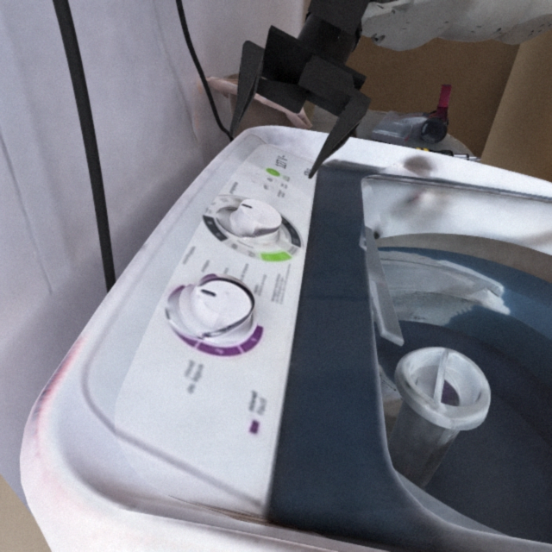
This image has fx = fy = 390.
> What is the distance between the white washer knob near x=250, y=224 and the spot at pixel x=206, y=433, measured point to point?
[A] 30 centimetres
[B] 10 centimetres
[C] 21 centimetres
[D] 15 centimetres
C
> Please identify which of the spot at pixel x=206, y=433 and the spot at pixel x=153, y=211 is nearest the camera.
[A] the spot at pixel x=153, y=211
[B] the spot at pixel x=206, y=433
B
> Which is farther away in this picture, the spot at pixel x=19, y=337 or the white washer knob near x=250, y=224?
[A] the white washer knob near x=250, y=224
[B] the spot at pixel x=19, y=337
A
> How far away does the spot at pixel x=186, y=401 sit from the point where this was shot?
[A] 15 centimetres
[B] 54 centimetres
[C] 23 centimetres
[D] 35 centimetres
C
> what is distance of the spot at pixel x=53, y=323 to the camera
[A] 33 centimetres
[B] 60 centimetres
A
